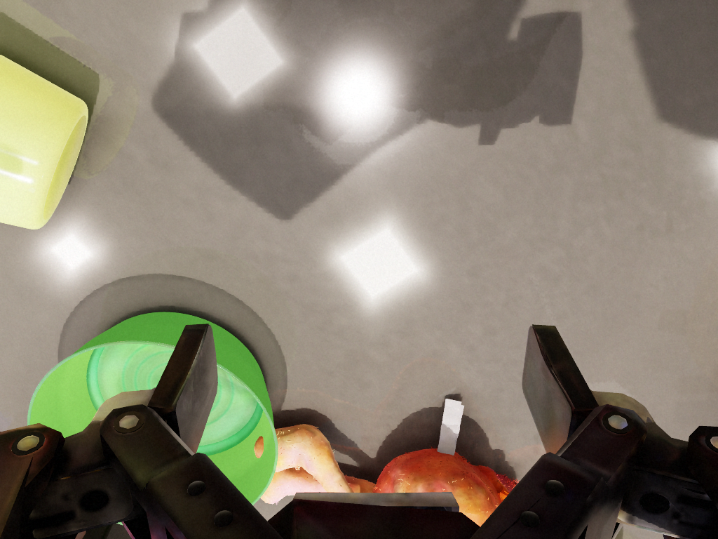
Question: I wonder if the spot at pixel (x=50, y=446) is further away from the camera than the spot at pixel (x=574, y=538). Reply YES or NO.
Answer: YES.

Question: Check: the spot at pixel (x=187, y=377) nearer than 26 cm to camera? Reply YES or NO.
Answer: YES.

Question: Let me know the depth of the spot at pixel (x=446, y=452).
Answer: Roughly 34.4 cm.

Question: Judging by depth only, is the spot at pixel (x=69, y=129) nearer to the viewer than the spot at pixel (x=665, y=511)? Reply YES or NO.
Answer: NO.

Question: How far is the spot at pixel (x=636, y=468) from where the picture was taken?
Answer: Roughly 12.9 cm.

